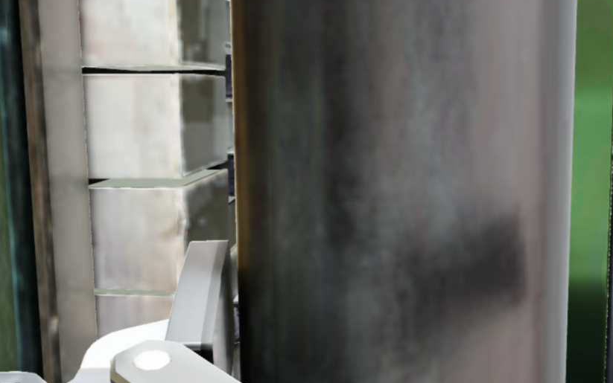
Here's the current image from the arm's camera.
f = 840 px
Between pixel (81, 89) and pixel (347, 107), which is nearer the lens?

Pixel (347, 107).

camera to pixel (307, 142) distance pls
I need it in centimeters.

Roughly 13.4 centimetres.

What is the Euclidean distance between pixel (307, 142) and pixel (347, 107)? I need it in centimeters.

Roughly 0.8 centimetres.

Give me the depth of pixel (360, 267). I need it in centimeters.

Roughly 13.8 centimetres.

